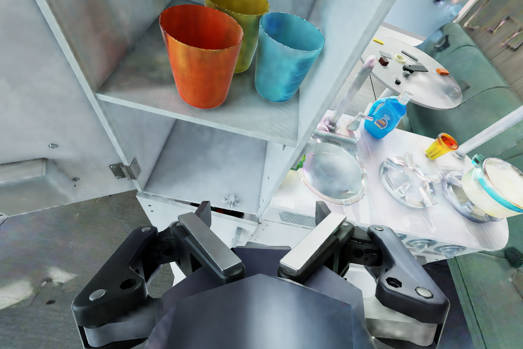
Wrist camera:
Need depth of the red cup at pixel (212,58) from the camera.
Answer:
Approximately 20.4 centimetres
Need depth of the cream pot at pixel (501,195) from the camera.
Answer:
Approximately 43.7 centimetres
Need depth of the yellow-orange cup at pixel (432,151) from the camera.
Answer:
Approximately 56.1 centimetres
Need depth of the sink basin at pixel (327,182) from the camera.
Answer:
Approximately 53.8 centimetres
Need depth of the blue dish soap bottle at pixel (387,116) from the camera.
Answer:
Approximately 51.5 centimetres
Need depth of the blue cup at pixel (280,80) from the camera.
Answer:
Approximately 26.8 centimetres
